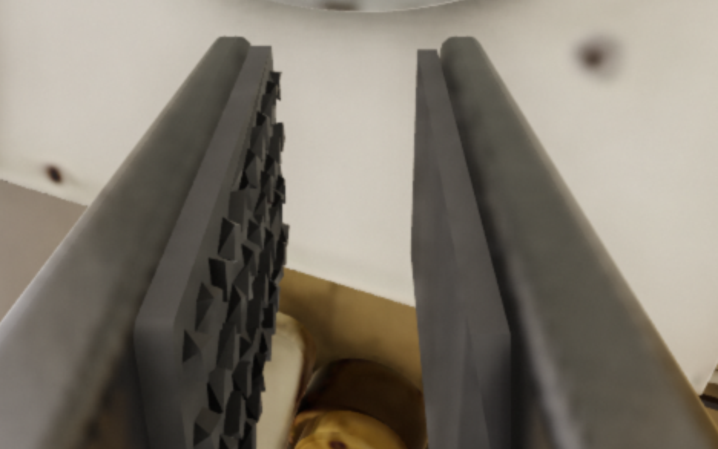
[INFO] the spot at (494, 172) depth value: 2.2 inches
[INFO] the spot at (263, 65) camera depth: 3.0 inches
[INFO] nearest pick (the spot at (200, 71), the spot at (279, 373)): the spot at (200, 71)
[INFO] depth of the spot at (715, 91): 4.3 inches
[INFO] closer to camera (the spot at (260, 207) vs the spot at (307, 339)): the spot at (260, 207)
